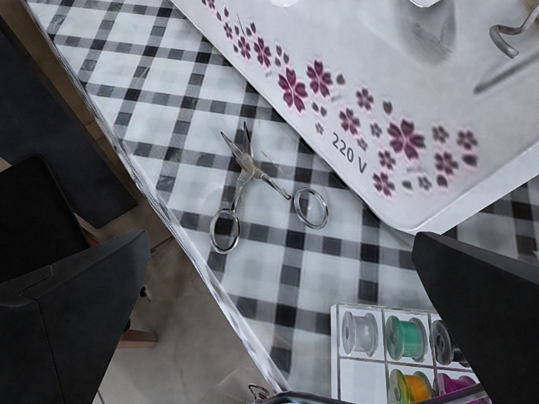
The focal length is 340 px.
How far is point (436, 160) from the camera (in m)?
0.14
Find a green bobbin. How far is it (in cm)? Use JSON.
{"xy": [414, 341], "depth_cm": 15.2}
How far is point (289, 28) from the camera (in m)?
0.17
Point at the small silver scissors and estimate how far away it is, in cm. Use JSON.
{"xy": [247, 160], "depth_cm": 20.8}
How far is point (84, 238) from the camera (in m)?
0.56
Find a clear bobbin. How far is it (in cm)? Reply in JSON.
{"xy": [363, 330], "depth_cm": 15.5}
